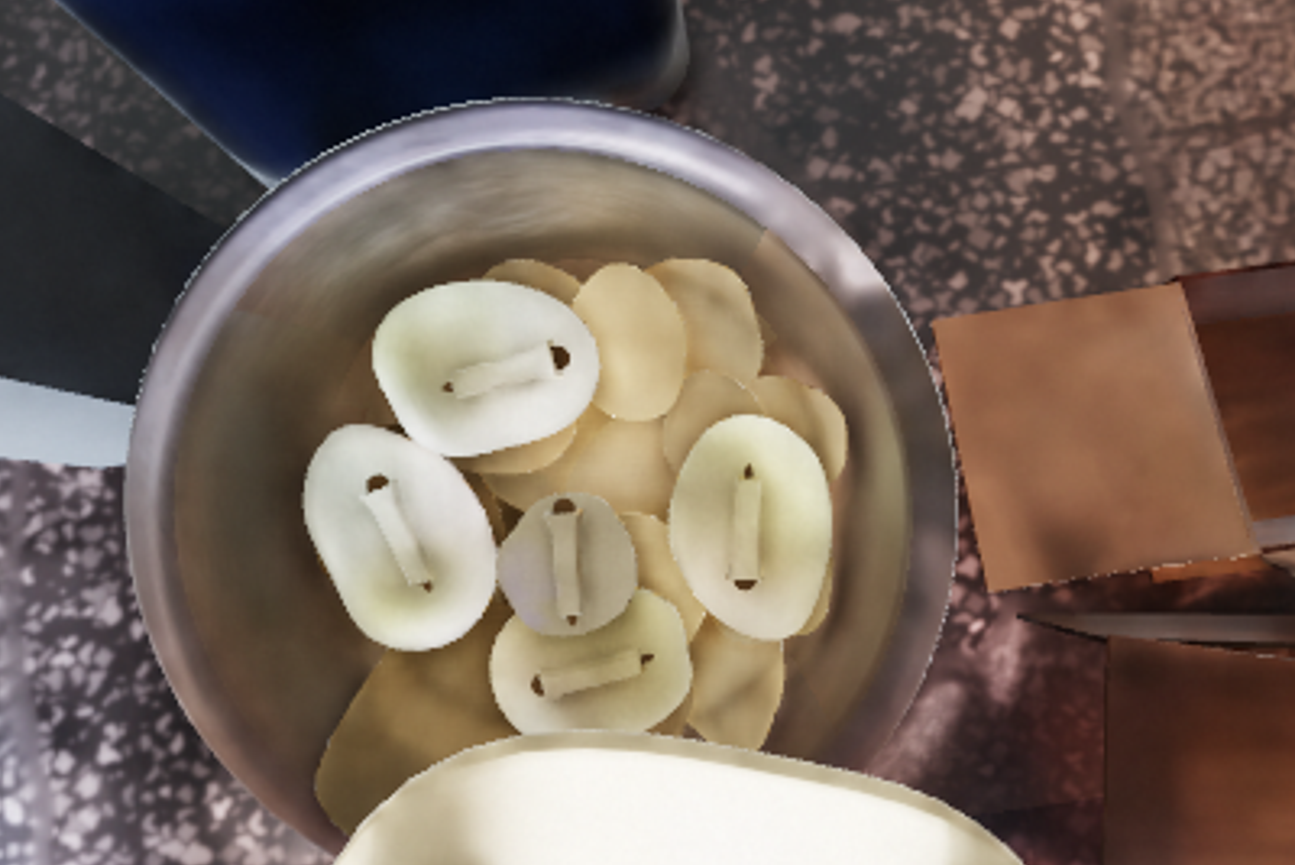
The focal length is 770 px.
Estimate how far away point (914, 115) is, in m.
0.586
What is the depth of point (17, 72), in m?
0.601
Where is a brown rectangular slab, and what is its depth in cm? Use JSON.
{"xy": [1115, 455], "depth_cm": 42.8}
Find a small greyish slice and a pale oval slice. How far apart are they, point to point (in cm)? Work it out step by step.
Small greyish slice: pixel (577, 555), depth ≈ 30.0 cm
Pale oval slice: pixel (454, 364), depth ≈ 29.6 cm
Offset across the image ≈ 8.7 cm
Depth offset = 30.0 - 29.6 = 0.4 cm
Total distance = √(offset across the image² + depth offset²) = √(8.7² + 0.4²) = 8.7 cm
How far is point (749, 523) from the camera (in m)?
0.300
